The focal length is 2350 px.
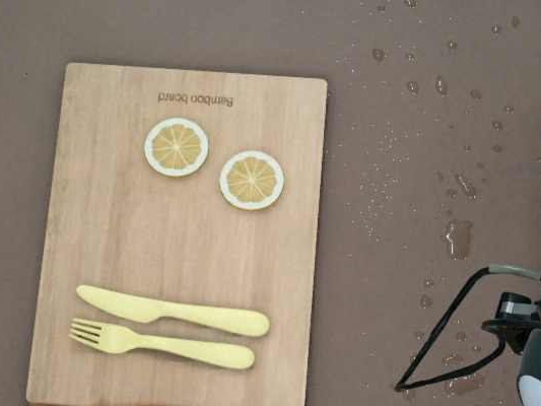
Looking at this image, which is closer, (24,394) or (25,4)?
(24,394)

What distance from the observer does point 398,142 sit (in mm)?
2140

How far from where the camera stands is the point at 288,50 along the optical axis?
217.8 cm

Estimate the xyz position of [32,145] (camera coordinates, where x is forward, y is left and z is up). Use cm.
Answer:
(213.8, 21.6, 5.2)

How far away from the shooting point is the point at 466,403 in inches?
80.21

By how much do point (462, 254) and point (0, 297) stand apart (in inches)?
16.19

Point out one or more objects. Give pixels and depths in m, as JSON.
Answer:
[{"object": "yellow fork", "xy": [195, 349], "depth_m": 2.031}, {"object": "yellow knife", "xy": [249, 321], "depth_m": 2.043}]

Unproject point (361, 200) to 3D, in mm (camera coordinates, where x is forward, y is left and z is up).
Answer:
(2116, -82, 2)

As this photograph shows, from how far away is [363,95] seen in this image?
2.159 meters

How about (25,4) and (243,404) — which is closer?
(243,404)

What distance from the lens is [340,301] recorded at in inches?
81.72

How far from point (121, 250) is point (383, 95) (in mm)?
286

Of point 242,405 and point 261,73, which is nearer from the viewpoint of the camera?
point 242,405

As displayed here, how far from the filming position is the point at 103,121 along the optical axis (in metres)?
2.129

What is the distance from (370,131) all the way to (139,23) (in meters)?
0.241

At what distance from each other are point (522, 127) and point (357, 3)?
196 mm

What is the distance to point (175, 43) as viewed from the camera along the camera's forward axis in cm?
218.1

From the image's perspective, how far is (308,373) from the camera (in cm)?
204.9
